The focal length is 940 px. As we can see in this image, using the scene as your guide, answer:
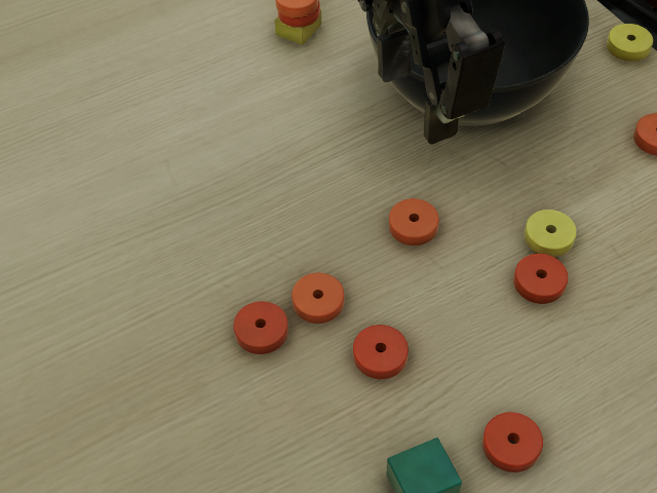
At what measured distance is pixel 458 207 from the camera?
700 mm

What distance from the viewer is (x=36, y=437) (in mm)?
598

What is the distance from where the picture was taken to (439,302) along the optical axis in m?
0.651

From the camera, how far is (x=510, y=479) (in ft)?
1.886

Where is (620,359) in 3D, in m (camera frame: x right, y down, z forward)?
(0.193, 0.075, 0.622)

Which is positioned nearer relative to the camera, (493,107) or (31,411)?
(31,411)

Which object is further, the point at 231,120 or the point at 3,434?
the point at 231,120

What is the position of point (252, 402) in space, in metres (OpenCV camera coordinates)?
(-0.050, 0.101, 0.609)

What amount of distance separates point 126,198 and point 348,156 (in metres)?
0.173

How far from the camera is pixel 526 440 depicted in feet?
1.897

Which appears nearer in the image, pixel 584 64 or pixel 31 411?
pixel 31 411

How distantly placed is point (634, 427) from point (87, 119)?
477mm

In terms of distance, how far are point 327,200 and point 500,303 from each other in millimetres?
151

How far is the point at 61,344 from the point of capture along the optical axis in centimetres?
63.8

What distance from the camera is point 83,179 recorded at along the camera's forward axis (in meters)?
0.726

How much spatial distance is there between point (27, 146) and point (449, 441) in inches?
16.00

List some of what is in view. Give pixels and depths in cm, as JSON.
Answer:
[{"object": "orange ring", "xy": [650, 130], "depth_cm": 72.7}, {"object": "red-orange ring", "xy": [518, 453], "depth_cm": 57.3}]

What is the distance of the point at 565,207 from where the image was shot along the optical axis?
27.48 inches
